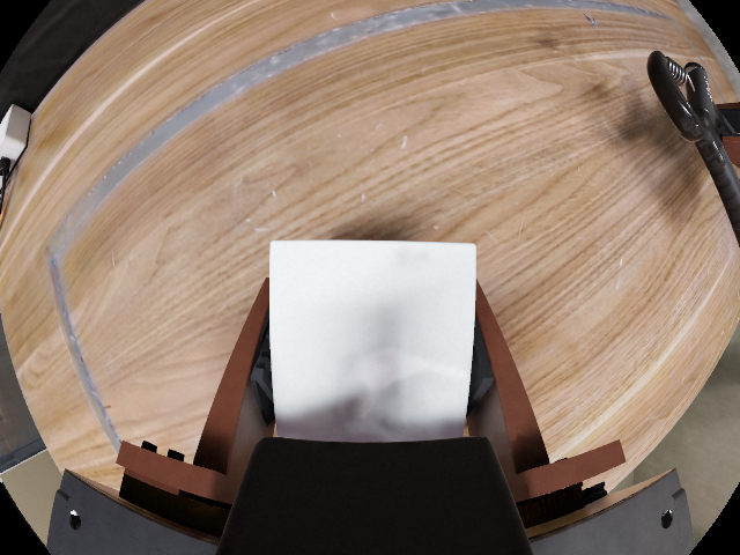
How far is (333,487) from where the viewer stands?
0.061 ft

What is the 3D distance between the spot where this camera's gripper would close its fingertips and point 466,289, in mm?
38

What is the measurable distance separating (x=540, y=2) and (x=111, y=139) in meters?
0.426

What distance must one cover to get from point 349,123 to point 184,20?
0.228 m

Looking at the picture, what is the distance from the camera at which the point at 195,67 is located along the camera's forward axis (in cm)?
16.1

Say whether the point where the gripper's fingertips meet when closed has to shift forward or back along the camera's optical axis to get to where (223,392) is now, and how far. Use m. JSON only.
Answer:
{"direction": "back", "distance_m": 0.039}

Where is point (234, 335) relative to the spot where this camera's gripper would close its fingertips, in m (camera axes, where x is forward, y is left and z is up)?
(0.063, 0.082, -0.025)

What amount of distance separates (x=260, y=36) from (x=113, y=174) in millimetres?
160

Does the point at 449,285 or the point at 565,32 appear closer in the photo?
the point at 449,285

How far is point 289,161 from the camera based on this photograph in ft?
0.528

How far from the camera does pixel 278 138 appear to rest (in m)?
0.161

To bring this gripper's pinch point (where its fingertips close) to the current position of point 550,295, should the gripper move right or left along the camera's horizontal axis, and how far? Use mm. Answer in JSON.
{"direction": "right", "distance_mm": 116}

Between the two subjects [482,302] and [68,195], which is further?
[68,195]

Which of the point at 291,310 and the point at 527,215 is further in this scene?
the point at 527,215

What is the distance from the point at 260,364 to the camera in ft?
0.220

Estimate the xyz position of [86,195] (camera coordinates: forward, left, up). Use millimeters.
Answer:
(160, 247, 71)

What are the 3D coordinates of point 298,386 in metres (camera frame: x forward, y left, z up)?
(0.070, 0.018, -0.028)

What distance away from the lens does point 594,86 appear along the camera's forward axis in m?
0.162

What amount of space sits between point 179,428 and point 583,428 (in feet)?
0.997

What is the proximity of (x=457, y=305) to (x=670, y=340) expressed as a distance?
0.279 metres

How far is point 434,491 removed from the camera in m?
0.018

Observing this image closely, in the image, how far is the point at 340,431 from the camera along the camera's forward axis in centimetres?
7.0

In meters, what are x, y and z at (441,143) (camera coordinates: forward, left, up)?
(0.161, -0.043, 0.081)

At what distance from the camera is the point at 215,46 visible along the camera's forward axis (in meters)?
0.161
